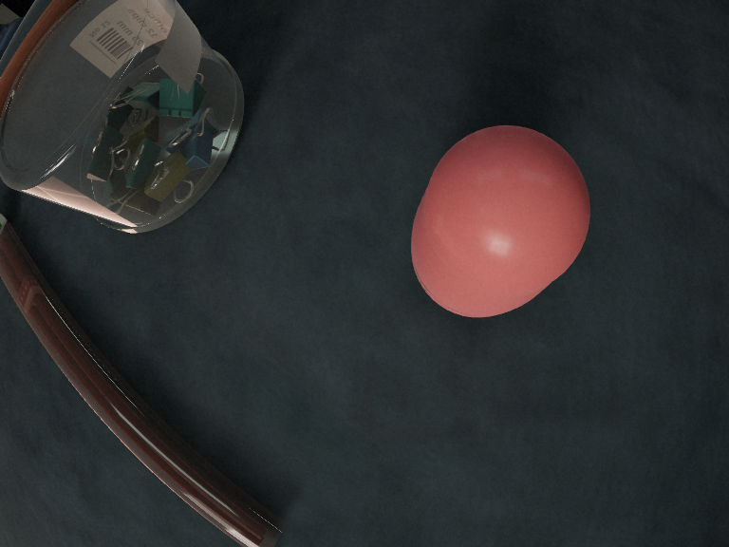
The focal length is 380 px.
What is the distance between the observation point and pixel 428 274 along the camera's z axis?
8.4cm

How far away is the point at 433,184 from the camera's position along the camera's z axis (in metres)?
0.063

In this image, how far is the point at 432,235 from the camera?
6.6 centimetres

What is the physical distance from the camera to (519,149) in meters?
0.053

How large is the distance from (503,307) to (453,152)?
36 mm

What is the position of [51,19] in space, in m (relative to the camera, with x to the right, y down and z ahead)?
(-0.257, -0.208, 0.182)

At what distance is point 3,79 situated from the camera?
17.4 cm

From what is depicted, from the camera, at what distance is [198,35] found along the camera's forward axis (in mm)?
116

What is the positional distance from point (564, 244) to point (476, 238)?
14 millimetres

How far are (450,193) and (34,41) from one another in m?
0.354

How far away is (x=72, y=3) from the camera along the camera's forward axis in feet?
0.622

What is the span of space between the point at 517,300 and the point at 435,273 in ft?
0.060

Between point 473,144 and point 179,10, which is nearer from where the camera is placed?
point 473,144

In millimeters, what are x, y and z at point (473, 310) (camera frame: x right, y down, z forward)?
(25, 8, 85)

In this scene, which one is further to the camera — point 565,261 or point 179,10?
point 179,10

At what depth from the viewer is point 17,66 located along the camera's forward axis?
17.9 cm

